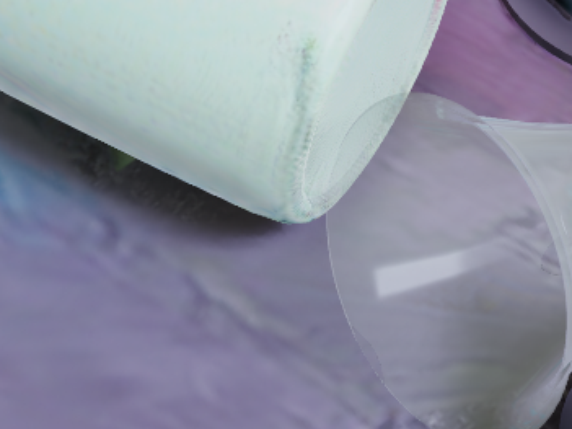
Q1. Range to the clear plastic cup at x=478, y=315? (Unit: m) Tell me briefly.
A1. About 0.250m from the camera.

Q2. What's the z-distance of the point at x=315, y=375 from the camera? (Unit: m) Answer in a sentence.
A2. That's 0.244m.

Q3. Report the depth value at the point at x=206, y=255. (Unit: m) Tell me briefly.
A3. About 0.258m.

